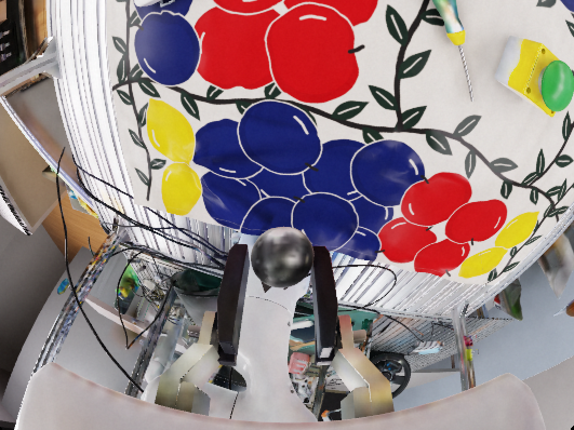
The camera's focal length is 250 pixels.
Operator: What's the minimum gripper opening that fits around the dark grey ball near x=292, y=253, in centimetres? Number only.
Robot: 3.0
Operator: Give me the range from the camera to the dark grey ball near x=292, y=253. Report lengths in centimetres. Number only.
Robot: 11.1
